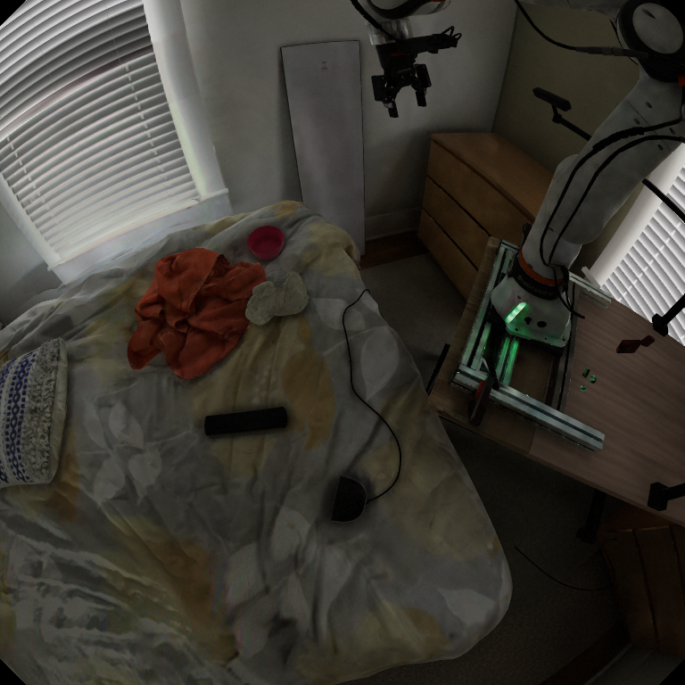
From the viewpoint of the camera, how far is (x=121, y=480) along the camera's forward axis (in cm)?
63.0

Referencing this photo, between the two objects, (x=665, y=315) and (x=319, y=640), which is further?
(x=665, y=315)

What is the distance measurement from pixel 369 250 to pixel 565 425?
5.477 ft

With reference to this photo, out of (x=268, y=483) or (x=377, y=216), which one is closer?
(x=268, y=483)

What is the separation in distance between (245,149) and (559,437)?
1.602 m

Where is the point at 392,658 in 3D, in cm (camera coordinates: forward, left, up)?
(42.5, -10.1, -64.7)

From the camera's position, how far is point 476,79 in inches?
47.80

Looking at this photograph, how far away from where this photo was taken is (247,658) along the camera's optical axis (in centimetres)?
41.8

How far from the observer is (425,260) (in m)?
1.931

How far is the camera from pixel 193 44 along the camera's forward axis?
2.477 feet

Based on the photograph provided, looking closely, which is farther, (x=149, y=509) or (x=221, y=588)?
(x=149, y=509)

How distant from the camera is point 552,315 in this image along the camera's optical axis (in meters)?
0.596

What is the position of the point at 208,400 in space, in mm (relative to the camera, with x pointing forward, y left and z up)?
(759, 341, -148)

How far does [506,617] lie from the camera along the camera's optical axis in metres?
0.886

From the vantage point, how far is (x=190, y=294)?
0.831 meters

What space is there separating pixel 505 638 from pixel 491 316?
4.540 ft

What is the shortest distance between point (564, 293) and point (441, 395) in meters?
0.372
